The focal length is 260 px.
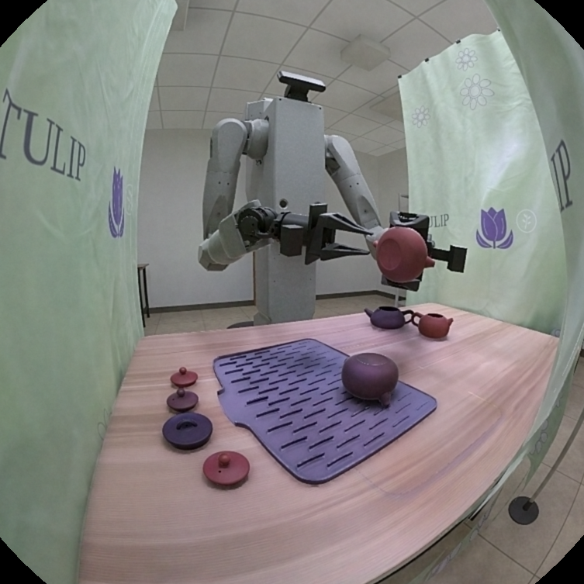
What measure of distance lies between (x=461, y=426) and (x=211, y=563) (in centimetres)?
30.6

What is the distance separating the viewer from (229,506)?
0.547 ft

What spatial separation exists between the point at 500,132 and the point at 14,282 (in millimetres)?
1111

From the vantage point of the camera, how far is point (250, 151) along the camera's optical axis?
0.809m

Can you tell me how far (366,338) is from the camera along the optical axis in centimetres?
57.9

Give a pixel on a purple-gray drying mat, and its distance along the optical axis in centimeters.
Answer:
(300, 381), 38.8 centimeters

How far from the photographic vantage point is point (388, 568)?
0.101 meters

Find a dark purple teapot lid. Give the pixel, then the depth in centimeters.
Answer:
(191, 434), 24.0 centimeters

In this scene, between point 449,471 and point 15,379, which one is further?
point 449,471

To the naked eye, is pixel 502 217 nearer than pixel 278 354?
No

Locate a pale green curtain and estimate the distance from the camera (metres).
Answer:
(576, 215), 0.088 metres

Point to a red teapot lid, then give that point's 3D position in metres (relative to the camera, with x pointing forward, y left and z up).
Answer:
[218, 470], at (0.195, 0.067, -0.163)

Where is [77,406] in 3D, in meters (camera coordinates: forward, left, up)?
(0.181, 0.214, -0.114)

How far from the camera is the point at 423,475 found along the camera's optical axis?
0.189 meters

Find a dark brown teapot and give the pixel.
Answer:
(364, 367)

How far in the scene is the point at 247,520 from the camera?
0.153 metres

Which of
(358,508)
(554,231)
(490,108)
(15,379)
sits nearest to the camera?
(15,379)

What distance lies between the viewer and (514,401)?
270 millimetres

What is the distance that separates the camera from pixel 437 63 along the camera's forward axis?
0.670 metres

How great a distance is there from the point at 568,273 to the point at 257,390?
390mm

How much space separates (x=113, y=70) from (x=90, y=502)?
54.0 centimetres

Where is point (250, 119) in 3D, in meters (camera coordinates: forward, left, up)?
(0.867, 0.164, 0.680)
